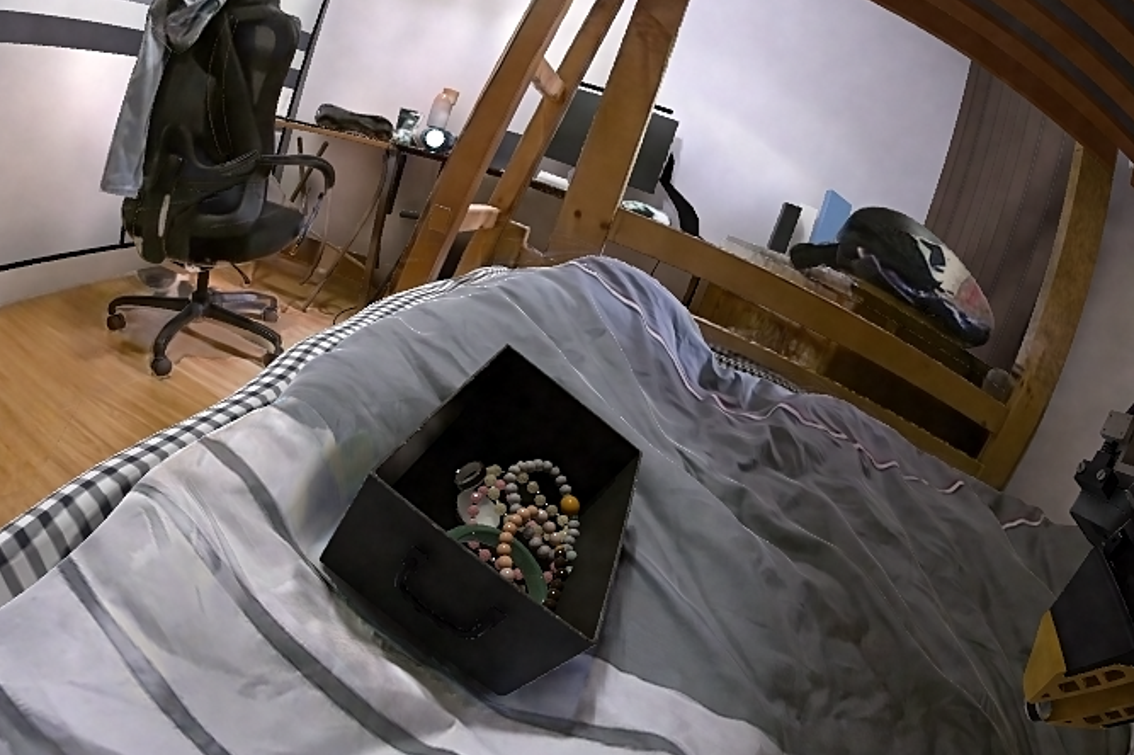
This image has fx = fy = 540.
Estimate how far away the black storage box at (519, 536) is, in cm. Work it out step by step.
Actual size ≈ 12.5 cm
Opposite edges: (401, 442), (606, 606)
Size in the image = √((606 − 401)² + (606 − 442)²) = 263 px
Depth = focal length × actual size ÷ size in the image = 540 × 12.5 ÷ 263 = 25.7 cm
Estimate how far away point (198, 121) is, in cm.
113.8
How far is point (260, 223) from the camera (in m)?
1.347
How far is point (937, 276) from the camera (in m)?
0.915
